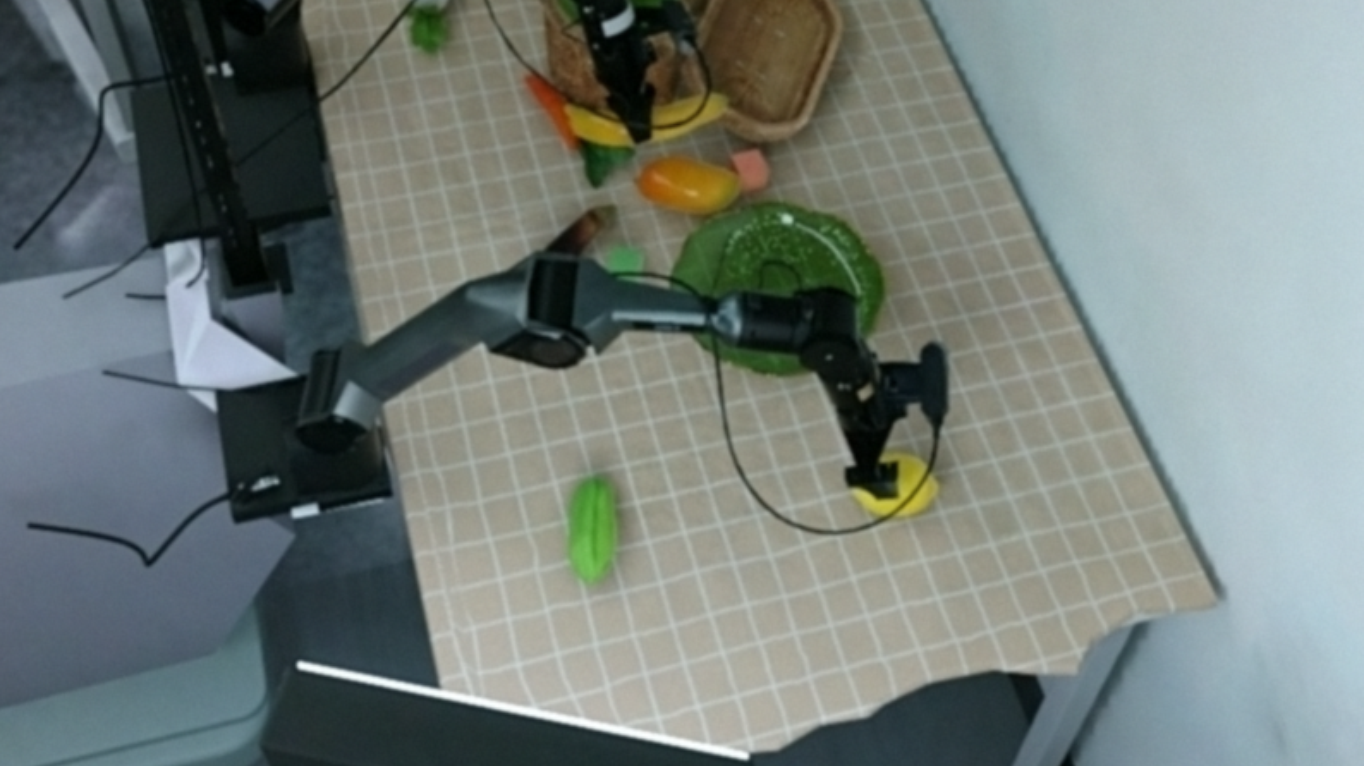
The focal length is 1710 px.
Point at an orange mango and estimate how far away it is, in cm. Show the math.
Pixel: (677, 182)
Edge pixels: (640, 172), (735, 199)
Size in the image = sqrt((735 - 640)**2 + (199 - 172)**2) = 99 px
Real size ~ 11.6 cm
Depth = focal length * real size / size in the image = 1710 * 11.6 / 99 = 200.4 cm
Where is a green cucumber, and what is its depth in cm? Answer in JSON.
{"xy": [588, 528], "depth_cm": 173.5}
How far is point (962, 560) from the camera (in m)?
1.799
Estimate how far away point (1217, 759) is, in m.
1.926
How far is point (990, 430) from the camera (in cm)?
189.9
